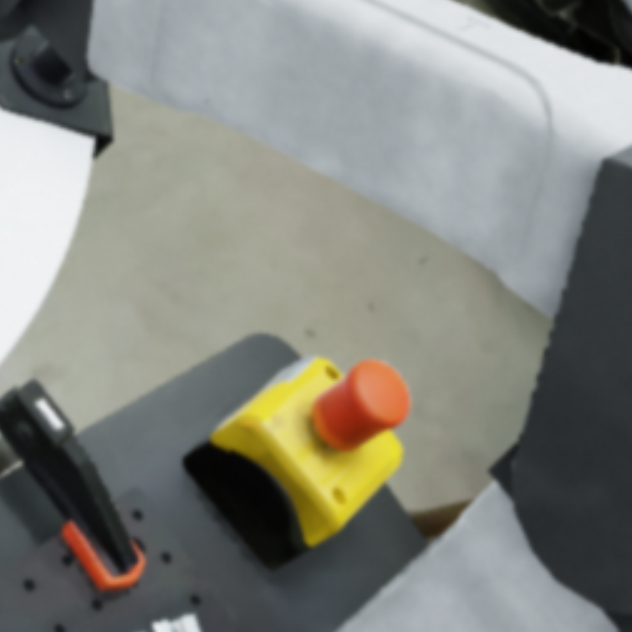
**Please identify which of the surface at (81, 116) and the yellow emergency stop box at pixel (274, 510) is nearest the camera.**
I'd say the yellow emergency stop box at pixel (274, 510).

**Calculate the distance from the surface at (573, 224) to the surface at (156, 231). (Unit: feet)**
About 5.7 feet apart.

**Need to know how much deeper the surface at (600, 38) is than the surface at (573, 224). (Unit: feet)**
6.8 feet, approximately.

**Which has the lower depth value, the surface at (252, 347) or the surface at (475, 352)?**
The closer one is the surface at (252, 347).

